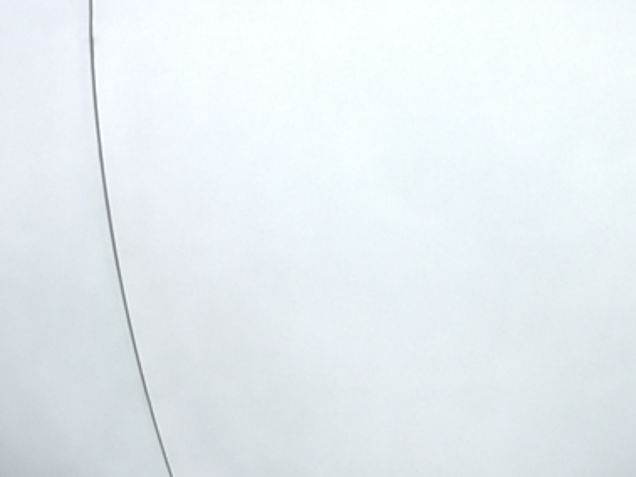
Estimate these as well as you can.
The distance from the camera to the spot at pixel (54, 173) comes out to 33.3 cm.
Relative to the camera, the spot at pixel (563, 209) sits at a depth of 22.8 cm.
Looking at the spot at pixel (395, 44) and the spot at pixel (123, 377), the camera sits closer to the spot at pixel (395, 44).
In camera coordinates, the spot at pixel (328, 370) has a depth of 30.4 cm.
